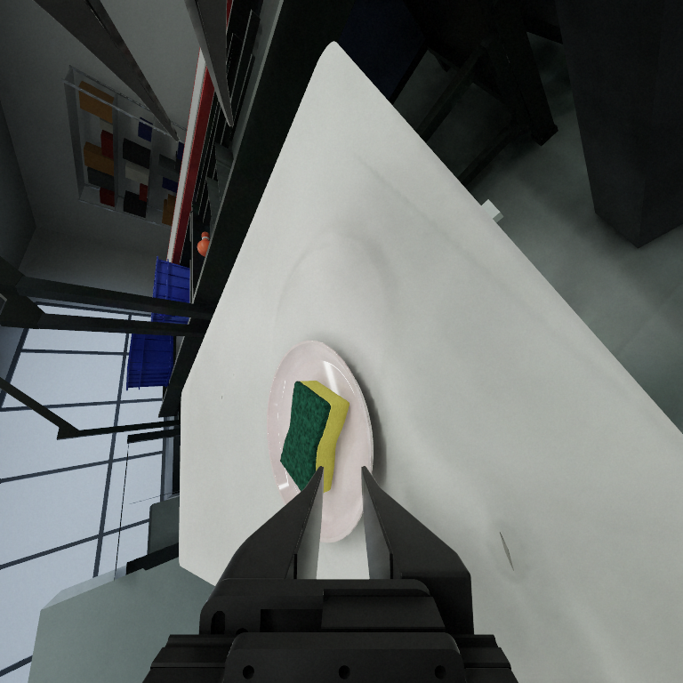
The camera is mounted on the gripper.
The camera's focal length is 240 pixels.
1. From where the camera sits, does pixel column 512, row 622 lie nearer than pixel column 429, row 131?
Yep.
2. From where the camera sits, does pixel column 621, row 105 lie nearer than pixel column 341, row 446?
Nope.
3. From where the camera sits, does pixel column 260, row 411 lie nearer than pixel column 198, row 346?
Yep.
